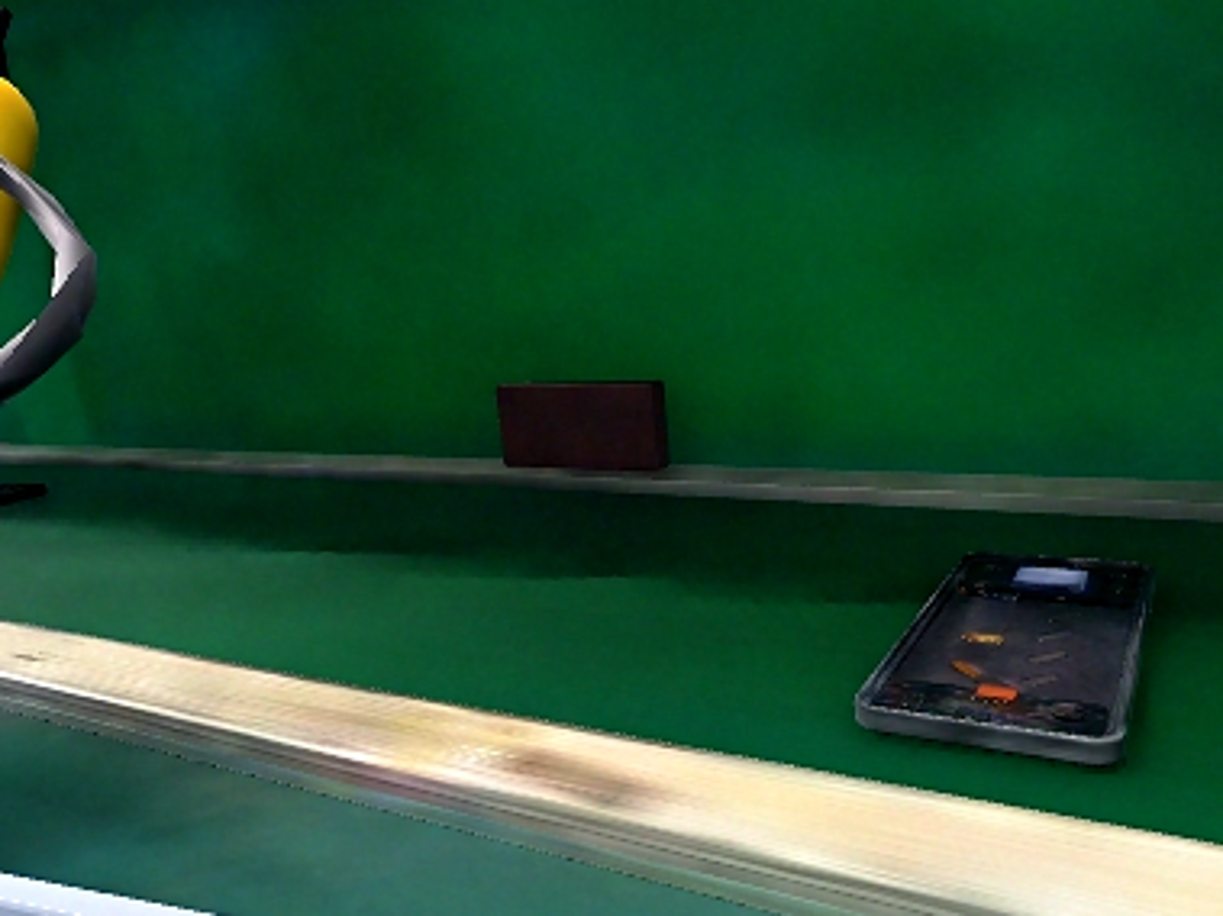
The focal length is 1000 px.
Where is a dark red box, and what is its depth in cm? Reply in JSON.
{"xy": [592, 424], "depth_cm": 70.9}
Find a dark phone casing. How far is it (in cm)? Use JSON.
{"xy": [989, 620], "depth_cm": 38.8}
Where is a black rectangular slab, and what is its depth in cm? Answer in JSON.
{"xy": [20, 491], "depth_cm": 82.2}
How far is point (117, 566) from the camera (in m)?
0.596
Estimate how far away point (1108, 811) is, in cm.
26.3
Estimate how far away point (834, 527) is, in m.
0.558
